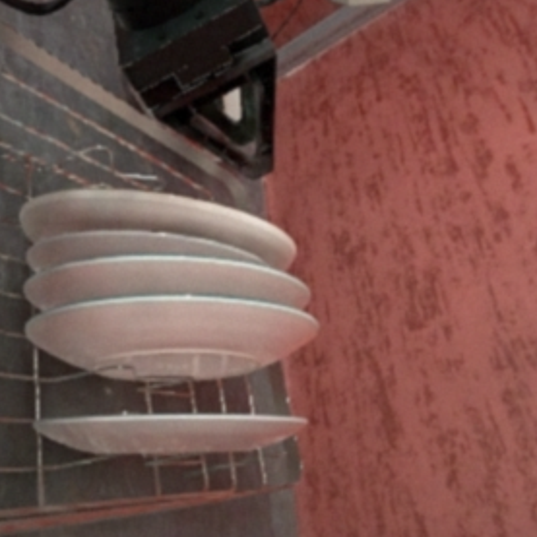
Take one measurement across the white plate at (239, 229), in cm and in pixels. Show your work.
Real size ≈ 17.8 cm
Edges: (21, 209), (292, 239)
Size in the image = √((292 − 21)² + (239 − 209)²) = 273 px
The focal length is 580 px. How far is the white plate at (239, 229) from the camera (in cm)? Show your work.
Depth = focal length × real size ÷ size in the image = 580 × 17.8 ÷ 273 = 37.8 cm
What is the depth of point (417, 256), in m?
0.724
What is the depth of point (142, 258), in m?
0.324
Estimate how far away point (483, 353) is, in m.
0.626
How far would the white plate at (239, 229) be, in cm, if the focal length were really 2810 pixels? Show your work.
Depth = focal length × real size ÷ size in the image = 2810 × 17.8 ÷ 273 = 183.2 cm
